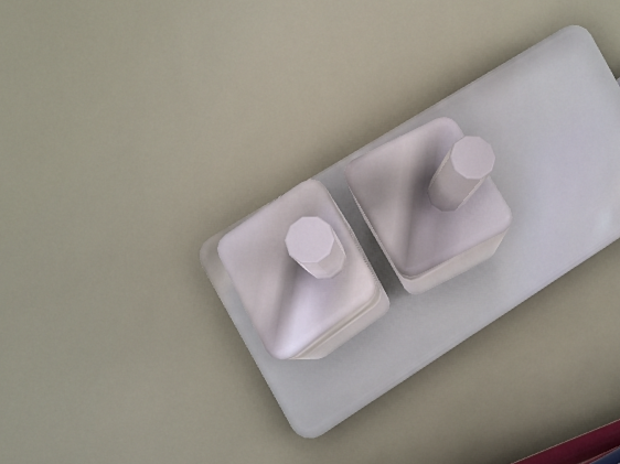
[INFO] the spot at column 387, row 107-the charger @ column 280, row 284 closer to camera: the charger @ column 280, row 284
[INFO] closest between the spot at column 471, row 297 and the spot at column 494, row 219: the spot at column 494, row 219
[INFO] farther object (the spot at column 246, row 94 | the spot at column 473, row 202): the spot at column 246, row 94
[INFO] distance from camera to the spot at column 600, row 302: 209 millimetres
[INFO] the spot at column 570, row 31 depth: 200 millimetres
